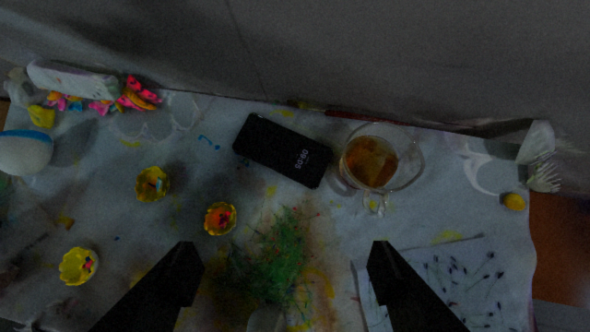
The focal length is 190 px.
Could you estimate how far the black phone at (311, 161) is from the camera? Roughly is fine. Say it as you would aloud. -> Thirty-two centimetres.
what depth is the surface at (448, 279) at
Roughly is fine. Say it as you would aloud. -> Twenty-eight centimetres.
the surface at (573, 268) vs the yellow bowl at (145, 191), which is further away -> The surface at (573, 268).
